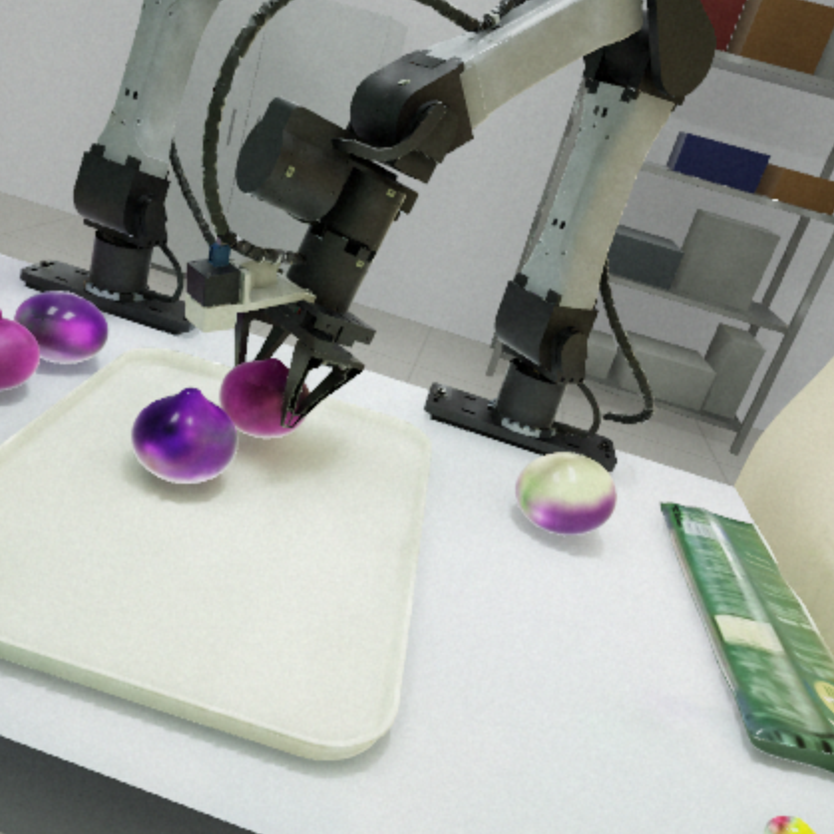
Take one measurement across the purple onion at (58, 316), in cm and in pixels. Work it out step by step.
Actual size ≈ 7.1 cm
Edge pixels: (42, 292), (87, 358)
Size in pixels = √((87 - 42)² + (358 - 292)²) = 80 px
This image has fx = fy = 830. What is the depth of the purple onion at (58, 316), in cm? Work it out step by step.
Distance = focal length · actual size / size in pixels = 830 · 7.1 / 80 = 73.7 cm
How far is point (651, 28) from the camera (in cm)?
66.6
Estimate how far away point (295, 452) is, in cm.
70.3
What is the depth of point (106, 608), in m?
0.471
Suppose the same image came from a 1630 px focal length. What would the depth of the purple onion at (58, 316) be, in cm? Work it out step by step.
Distance = focal length · actual size / size in pixels = 1630 · 7.1 / 80 = 144.7 cm
